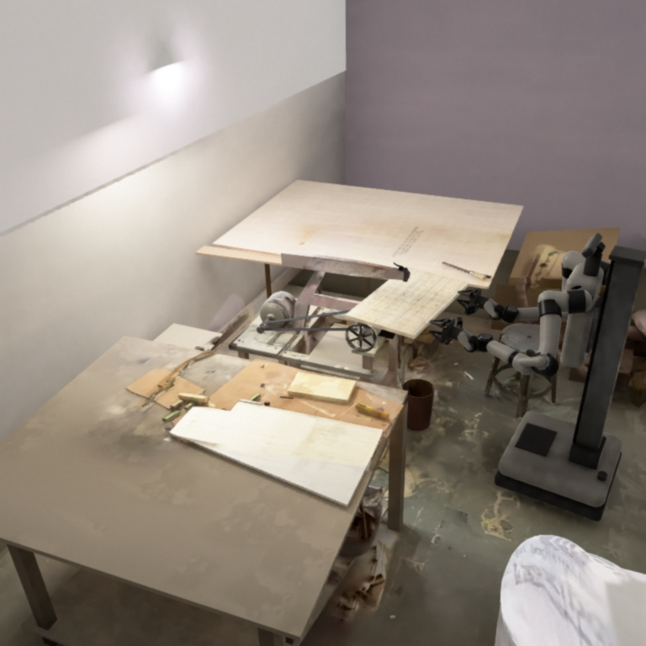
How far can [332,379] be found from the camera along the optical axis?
9.024 ft

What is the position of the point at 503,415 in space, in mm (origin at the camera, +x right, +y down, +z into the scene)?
(997, 509, 3728)

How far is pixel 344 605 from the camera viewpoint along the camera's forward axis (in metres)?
2.713

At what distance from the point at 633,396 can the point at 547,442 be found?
0.876m

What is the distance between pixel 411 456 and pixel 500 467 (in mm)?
486

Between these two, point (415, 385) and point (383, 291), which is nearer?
point (383, 291)

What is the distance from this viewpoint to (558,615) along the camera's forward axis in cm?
214.6

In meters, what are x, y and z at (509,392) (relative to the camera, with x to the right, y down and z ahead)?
(1.020, 0.380, 3.697)

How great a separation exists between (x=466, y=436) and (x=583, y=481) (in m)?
0.715

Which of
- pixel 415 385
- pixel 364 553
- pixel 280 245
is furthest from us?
pixel 280 245

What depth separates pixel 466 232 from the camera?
405.8 centimetres

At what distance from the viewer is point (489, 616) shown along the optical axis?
2.655 meters

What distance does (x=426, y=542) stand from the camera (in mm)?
2972

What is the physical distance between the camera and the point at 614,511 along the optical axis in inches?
122.23

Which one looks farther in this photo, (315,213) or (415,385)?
(315,213)

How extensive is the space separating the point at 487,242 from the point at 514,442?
1.250m

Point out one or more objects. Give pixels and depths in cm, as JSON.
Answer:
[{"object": "brown hardboard sheet", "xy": [273, 386], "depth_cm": 275.2}, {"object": "grey stool", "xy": [521, 410], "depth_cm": 369.0}]

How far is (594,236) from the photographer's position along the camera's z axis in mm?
2700
